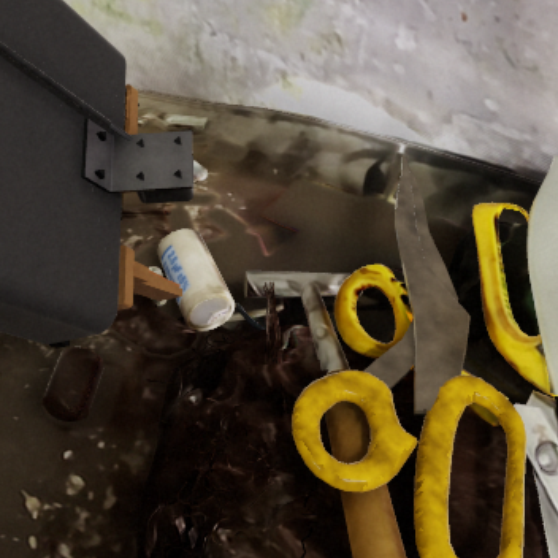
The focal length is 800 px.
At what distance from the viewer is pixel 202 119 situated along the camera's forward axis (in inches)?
23.24

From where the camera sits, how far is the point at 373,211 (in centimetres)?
54.0

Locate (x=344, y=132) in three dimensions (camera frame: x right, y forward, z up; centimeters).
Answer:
(4.6, 55.7, 10.4)

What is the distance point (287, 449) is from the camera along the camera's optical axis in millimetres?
369

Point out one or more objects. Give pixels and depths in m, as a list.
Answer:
- yellow handled scissors [555, 477]: 0.360 m
- off-white cylinder [198, 268]: 0.457 m

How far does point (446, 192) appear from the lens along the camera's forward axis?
0.530 meters

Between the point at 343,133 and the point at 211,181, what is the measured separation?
9.9cm

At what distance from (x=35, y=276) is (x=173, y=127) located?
0.327 m

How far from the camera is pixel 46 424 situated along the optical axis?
41.4cm

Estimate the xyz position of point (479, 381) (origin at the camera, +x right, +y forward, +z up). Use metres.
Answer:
(0.092, 0.374, -0.046)

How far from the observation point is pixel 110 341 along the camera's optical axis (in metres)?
0.453

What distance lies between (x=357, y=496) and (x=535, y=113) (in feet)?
0.886

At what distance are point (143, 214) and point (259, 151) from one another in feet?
0.334

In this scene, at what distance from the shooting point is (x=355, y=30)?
0.505 m

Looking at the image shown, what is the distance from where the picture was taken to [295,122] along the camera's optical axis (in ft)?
1.876
